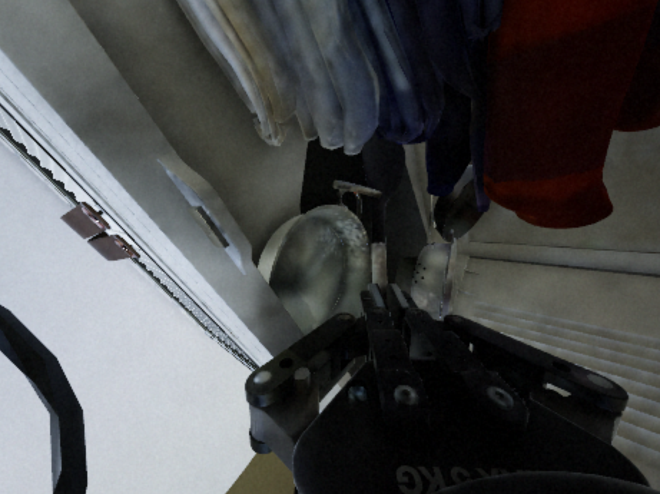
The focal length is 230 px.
The utensil seen at (355, 188) lies at roughly 15.7 cm from the camera.
The distance from the camera to the red cloth seen at (551, 75) is 5.9 cm.
The camera is separated from the hanging blue-grey cloth seen at (297, 32) by 7.6 cm.
The depth of the spot at (216, 216) is 6.9 cm.
The front-to-back separation from the spot at (380, 477) back to the spot at (256, 257) is 8.2 cm.
